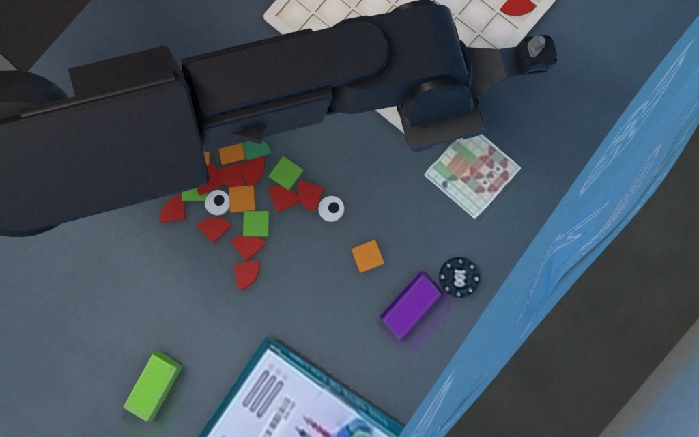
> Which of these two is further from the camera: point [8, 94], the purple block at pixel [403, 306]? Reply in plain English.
The more distant is the purple block at pixel [403, 306].
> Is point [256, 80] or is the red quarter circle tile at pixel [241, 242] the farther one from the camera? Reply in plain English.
The red quarter circle tile at pixel [241, 242] is the farther one.
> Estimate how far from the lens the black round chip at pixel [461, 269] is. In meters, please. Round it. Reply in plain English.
Around 1.13 m.
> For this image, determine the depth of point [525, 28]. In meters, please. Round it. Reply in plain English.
1.17 m or so.
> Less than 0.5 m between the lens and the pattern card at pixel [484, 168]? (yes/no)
No
